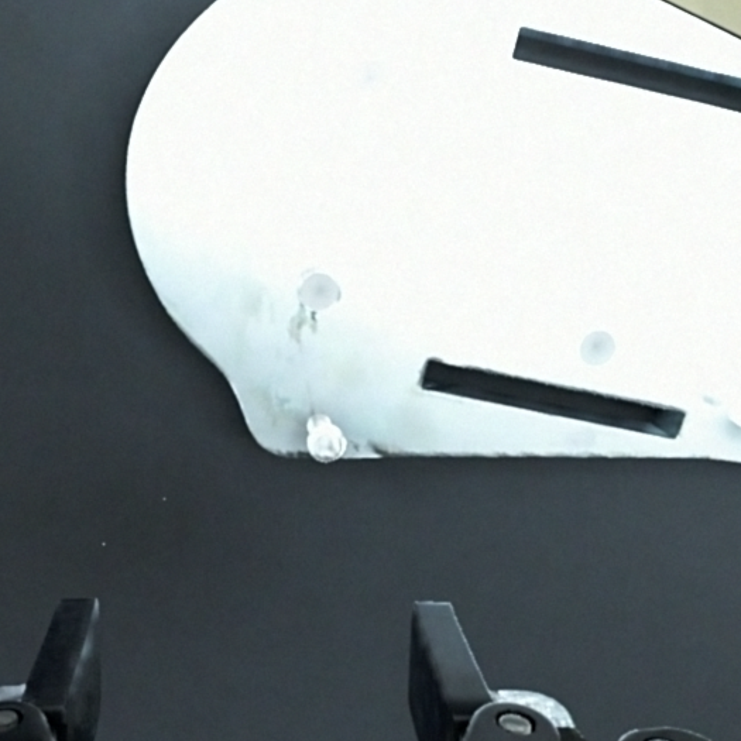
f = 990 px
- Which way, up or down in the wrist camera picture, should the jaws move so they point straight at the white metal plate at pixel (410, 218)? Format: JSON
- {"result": "up"}
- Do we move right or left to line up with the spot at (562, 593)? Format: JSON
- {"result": "right"}
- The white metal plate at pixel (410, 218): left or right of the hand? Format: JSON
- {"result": "right"}
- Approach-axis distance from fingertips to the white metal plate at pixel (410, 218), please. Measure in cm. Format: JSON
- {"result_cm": 16.0}
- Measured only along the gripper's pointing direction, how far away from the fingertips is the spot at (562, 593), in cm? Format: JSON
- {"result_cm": 18.8}
